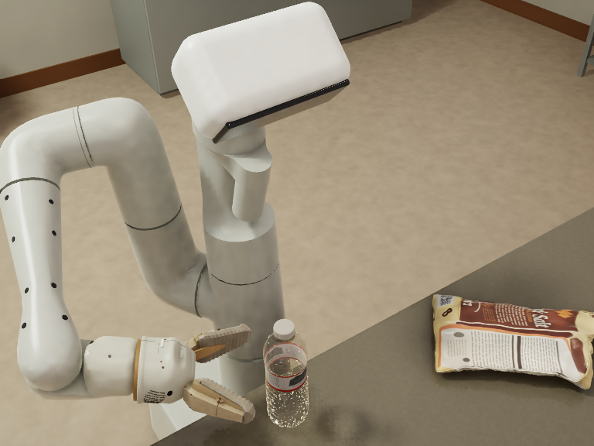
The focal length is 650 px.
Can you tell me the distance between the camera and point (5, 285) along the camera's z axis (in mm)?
2445

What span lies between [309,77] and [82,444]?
1.497 metres

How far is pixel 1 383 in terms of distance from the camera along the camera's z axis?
2.092 metres

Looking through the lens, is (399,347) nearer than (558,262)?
Yes

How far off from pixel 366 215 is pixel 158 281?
157.0cm

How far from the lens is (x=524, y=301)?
46.61 inches

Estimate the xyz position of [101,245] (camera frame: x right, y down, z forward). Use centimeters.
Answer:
(-78.9, 8.9, 261.6)

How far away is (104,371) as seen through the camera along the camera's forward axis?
0.851 metres

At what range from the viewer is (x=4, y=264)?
99.86 inches

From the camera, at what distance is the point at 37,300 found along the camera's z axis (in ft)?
2.817

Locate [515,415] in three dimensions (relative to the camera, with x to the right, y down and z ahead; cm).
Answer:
(33.7, 29.6, 99.8)

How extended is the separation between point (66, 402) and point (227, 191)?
1.248 m

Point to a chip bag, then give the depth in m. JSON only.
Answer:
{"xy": [540, 352], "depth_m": 1.037}

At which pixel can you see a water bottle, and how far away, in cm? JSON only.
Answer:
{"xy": [295, 401], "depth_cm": 93.7}

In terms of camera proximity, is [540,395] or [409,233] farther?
[409,233]

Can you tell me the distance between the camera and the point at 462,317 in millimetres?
1089

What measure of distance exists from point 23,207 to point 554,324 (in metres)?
0.851

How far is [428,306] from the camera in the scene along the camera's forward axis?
117.9 cm

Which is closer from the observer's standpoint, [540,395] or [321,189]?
[540,395]
